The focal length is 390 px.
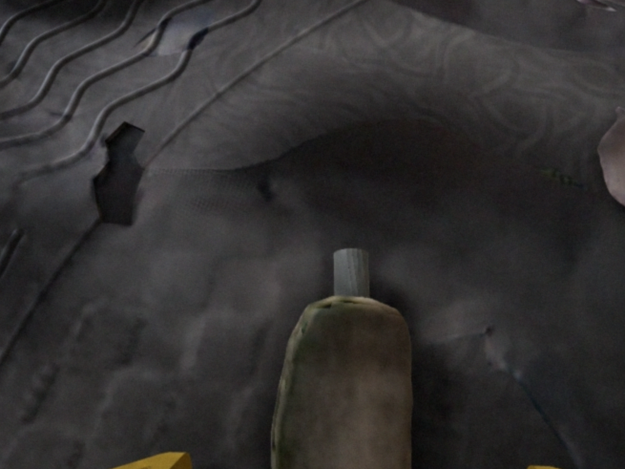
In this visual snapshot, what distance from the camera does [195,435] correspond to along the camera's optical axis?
117mm

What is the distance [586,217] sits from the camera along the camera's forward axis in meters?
0.131

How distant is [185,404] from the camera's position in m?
0.120

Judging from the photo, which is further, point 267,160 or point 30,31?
point 30,31

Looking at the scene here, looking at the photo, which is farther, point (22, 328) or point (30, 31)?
point (30, 31)

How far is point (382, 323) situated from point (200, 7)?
0.518 feet

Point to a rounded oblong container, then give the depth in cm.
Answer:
(343, 365), 10.1 cm

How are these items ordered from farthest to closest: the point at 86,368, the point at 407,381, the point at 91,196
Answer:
the point at 91,196
the point at 86,368
the point at 407,381

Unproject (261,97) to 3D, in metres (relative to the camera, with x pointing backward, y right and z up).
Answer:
(-0.156, -0.019, 0.054)

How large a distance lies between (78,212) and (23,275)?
27 mm

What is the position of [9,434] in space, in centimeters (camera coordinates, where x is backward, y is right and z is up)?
(-12.0, -9.0, -6.0)

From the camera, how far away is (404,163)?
142 millimetres

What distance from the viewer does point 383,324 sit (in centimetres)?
10.2

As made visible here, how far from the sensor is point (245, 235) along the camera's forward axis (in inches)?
5.38

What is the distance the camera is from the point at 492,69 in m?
0.154

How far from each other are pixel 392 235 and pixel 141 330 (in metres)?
0.088

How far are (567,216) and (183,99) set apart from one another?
0.150 meters

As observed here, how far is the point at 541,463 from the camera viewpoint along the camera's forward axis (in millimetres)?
107
